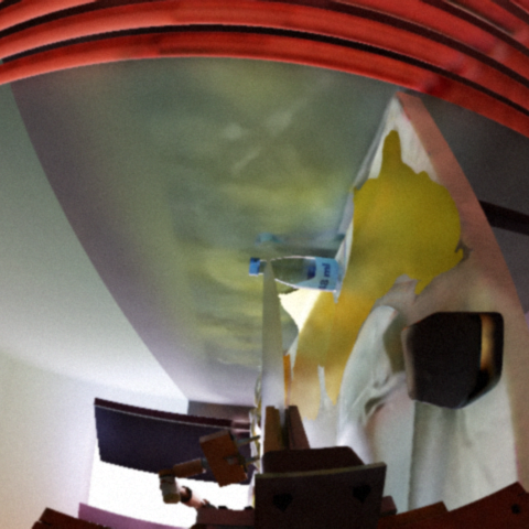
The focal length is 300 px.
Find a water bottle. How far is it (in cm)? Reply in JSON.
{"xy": [327, 269], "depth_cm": 49.4}
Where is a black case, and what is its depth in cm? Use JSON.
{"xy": [455, 351], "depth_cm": 15.7}
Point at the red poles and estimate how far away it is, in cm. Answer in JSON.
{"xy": [96, 20], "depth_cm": 20.4}
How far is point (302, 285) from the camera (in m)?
0.502
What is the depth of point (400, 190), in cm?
28.9
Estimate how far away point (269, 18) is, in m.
0.213
